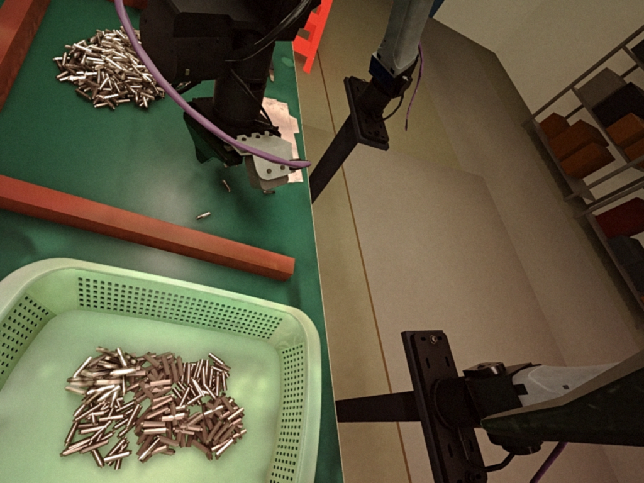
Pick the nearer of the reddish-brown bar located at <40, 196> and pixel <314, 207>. The reddish-brown bar located at <40, 196>.
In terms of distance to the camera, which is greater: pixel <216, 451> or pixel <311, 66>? Pixel <311, 66>.
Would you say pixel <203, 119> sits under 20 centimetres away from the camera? No.
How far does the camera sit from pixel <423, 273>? 166.8 centimetres.
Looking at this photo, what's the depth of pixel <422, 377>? 45.3 centimetres.
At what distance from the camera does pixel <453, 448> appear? 41.9 centimetres.
